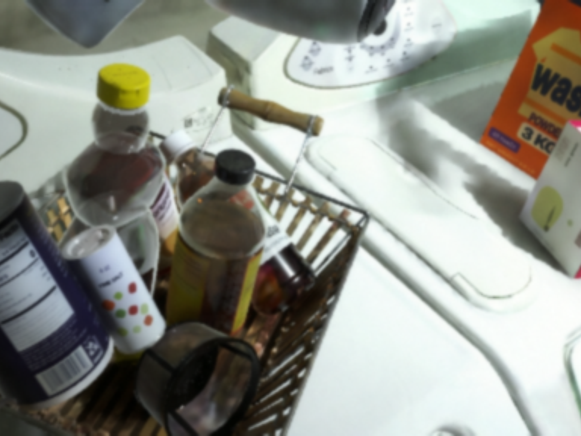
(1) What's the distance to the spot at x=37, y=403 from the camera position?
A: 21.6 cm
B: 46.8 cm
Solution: B
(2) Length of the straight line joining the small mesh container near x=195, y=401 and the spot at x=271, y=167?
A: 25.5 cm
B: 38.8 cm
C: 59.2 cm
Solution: B
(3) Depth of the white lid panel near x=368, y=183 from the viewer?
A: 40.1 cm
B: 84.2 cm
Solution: B
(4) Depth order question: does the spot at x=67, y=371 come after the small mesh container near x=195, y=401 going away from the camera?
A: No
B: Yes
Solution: A
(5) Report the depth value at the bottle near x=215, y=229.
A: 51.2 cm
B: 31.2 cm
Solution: A
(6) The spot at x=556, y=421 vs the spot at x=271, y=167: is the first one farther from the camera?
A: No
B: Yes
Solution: A
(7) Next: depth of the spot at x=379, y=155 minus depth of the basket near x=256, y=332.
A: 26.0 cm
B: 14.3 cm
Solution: A
